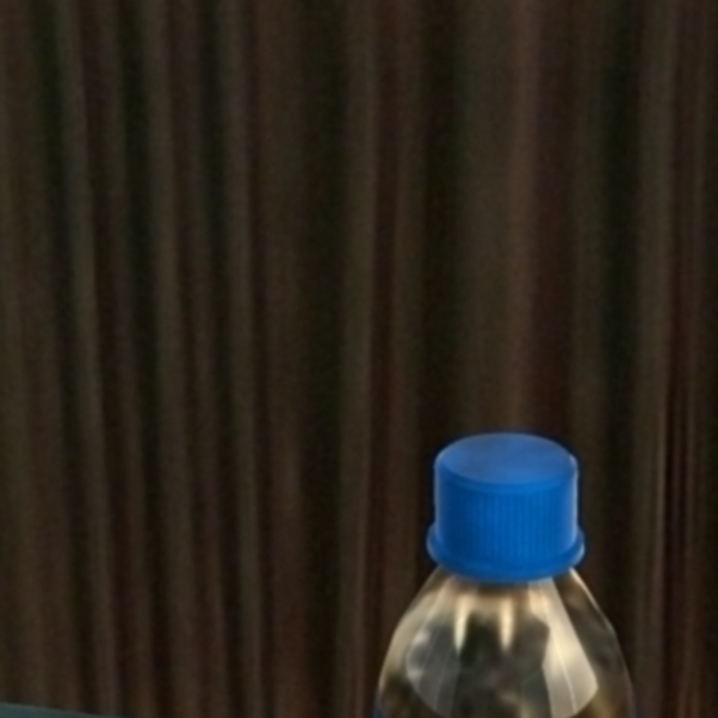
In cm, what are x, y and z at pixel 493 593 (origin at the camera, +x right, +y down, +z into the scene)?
(2.8, 4.9, 33.8)

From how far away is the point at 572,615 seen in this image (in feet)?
1.120

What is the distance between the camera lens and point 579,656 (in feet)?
1.112

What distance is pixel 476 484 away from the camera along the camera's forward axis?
0.330 metres

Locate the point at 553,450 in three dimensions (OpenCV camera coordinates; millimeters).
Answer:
(42, 20, 345)

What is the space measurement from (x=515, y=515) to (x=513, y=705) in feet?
0.131

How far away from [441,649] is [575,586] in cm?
3.3

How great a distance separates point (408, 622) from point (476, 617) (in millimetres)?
20

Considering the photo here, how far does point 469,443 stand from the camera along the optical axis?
350 millimetres

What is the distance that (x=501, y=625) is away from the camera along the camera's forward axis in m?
0.336

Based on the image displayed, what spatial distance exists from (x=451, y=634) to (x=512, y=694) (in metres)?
0.018

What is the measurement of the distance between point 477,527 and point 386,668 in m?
0.046

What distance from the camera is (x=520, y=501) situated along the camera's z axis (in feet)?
1.079

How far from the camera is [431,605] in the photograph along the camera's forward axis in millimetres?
347

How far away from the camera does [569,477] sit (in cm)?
33.5

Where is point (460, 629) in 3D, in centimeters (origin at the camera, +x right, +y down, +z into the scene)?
(2.1, 5.7, 33.9)

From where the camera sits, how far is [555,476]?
0.332m
